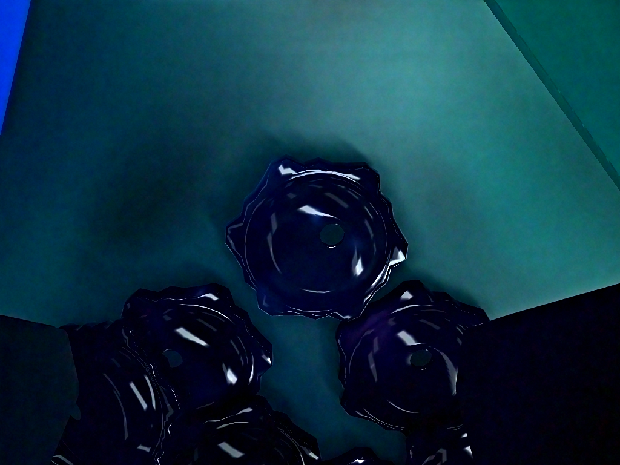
Work out how far the gripper fingertips are from the black scalloped disc located at [278, 255].
7.9 centimetres

pointing at the spot at pixel [431, 403]: required horizontal and vertical move
Right: 4.0 centimetres; down: 7.2 centimetres

Check whether the spot at pixel [174, 342] lies right of the TCP. (Y/N)
N

For alignment with the spot at pixel [206, 339], is a left correction of the hand required? (Y/N)
Y

Looking down the gripper's axis, how far ahead of the tips is the spot at pixel [431, 403]?
6.5 centimetres

